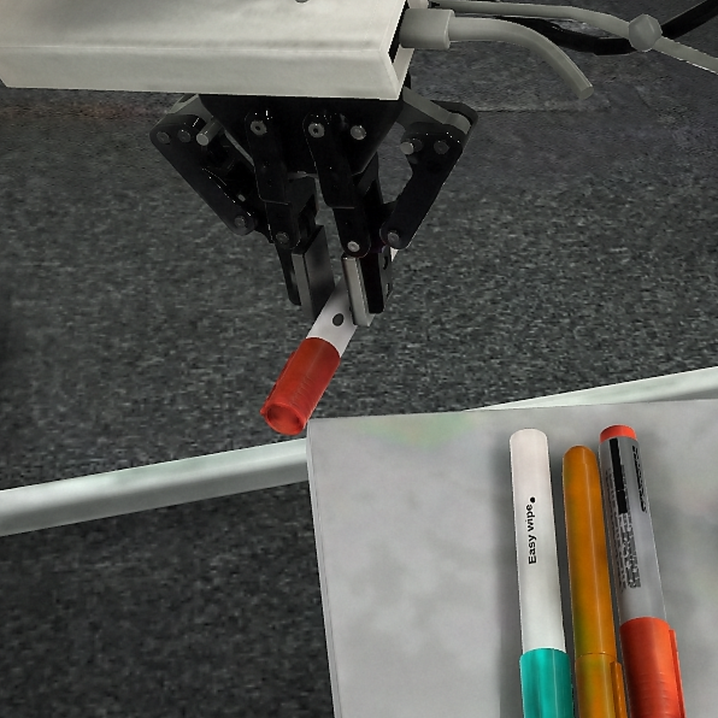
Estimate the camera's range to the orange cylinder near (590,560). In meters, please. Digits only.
0.47
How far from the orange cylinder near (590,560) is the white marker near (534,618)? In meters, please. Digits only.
0.04
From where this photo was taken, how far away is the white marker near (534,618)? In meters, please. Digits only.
0.45
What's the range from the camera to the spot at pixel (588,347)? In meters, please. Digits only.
1.58
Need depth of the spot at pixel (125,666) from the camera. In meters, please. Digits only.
1.23
